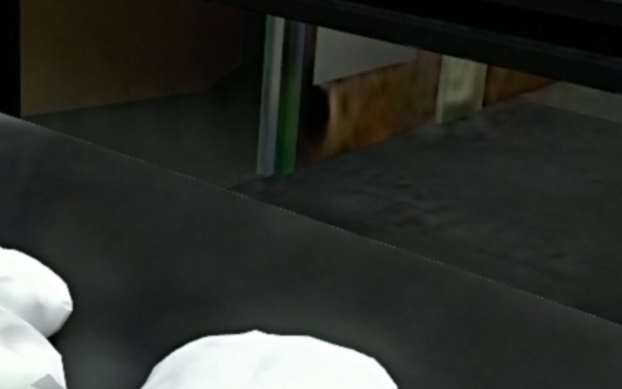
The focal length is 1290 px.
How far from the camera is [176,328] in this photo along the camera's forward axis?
22.6cm

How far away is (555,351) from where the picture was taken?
0.753 ft

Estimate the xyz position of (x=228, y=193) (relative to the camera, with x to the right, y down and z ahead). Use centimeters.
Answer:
(-1.9, 0.0, 29.5)

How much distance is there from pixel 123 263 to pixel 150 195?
41 mm

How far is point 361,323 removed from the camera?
0.767ft

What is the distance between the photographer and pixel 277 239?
271 millimetres

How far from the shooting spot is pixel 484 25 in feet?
1.003

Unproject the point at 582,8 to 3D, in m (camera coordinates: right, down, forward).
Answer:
(0.058, -0.040, 0.284)

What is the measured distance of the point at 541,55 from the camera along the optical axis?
0.292 m

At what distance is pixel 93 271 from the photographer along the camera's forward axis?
9.70 inches

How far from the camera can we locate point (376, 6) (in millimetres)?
323

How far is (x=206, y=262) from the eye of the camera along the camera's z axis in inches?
10.05

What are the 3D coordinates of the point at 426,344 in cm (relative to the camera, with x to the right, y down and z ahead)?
(2.0, 2.6, 22.8)
